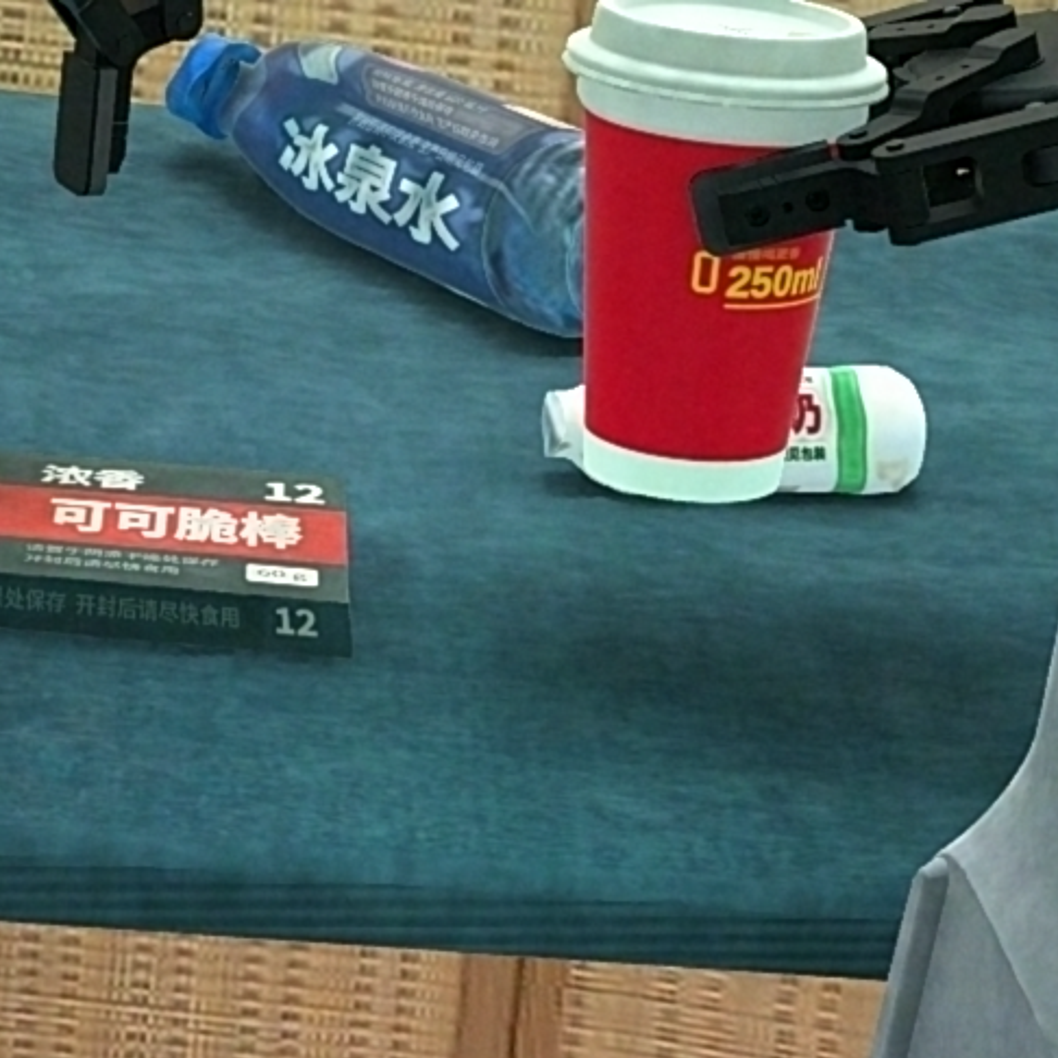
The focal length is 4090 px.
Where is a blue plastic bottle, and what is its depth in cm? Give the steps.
Location: (358, 112)
Opposite edges: (386, 258), (457, 80)
Span in the image = sqrt((457 - 386)^2 + (258 - 80)^2) = 192 px
Real span: about 7.2 cm
Depth = focal length * real span / span in the image = 4090 * 7.2 / 192 = 153.4 cm
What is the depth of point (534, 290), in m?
1.376
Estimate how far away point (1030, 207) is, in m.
1.035
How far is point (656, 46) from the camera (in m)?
1.052
